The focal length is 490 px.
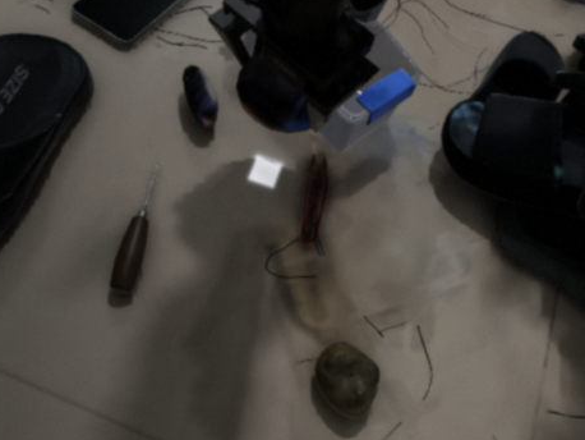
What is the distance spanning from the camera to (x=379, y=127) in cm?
57.8

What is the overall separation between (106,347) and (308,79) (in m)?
0.284

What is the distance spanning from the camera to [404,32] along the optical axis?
0.646m

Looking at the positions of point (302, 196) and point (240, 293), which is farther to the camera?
point (302, 196)

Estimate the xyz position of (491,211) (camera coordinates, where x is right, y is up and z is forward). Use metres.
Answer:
(0.235, 0.010, 0.559)

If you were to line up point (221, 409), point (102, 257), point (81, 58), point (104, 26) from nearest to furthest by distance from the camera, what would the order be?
point (221, 409) → point (102, 257) → point (81, 58) → point (104, 26)

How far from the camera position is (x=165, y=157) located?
0.515m

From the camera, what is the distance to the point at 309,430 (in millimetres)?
435

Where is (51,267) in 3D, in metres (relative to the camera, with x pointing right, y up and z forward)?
(-0.214, -0.043, 0.454)

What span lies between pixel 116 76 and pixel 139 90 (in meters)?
0.029

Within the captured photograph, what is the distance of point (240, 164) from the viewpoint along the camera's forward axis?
527 millimetres

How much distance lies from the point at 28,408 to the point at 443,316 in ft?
1.254

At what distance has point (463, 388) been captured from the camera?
472mm

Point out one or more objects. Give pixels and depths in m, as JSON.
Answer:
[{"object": "smartphone", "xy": [139, 3], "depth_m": 0.573}]

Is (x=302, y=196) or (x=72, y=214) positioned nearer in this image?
(x=72, y=214)

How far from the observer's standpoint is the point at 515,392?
1.574ft

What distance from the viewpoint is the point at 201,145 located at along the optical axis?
52.7 centimetres

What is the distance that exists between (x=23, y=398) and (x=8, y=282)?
100mm
